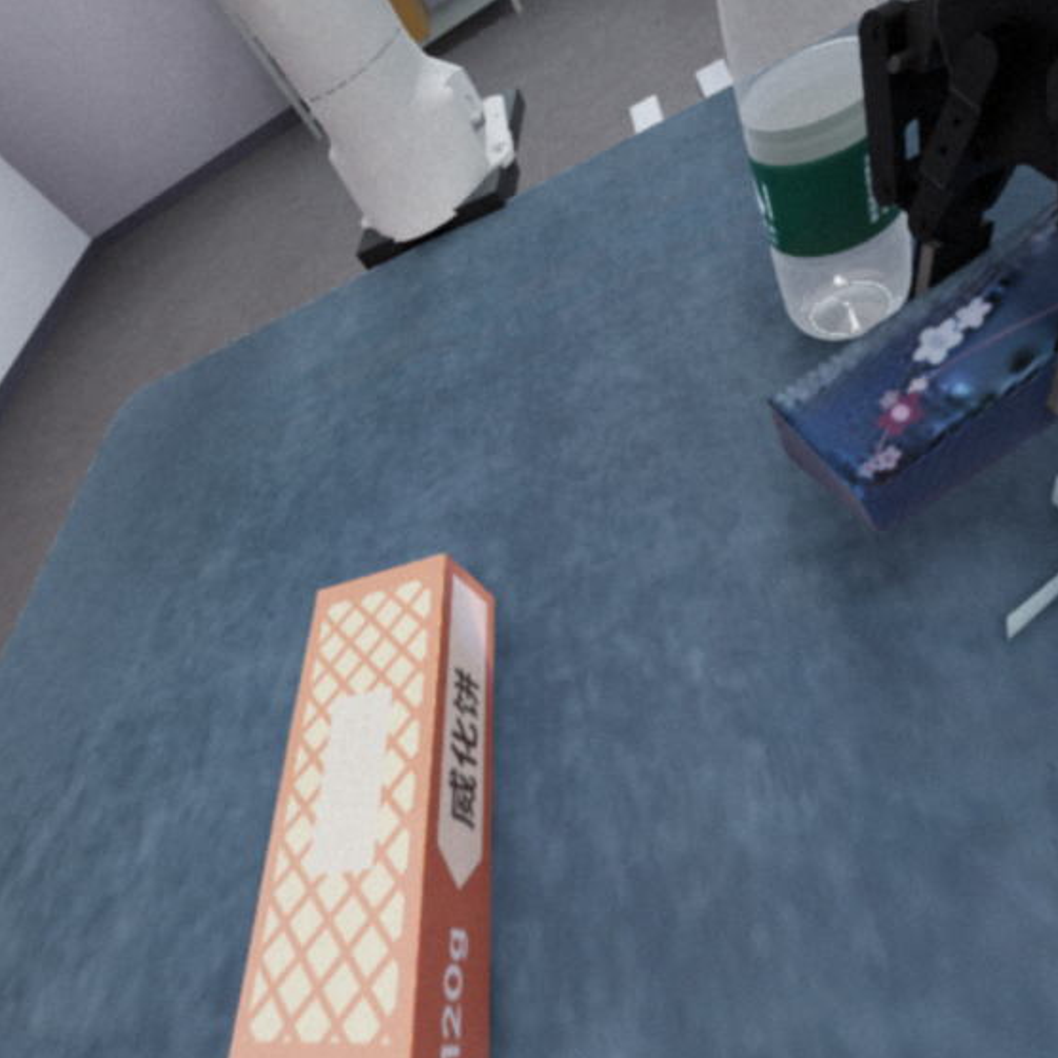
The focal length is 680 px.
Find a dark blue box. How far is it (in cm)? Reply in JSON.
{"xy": [980, 404], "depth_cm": 20.8}
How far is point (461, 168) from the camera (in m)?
0.654
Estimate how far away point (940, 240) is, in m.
0.231
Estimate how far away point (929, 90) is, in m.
0.219
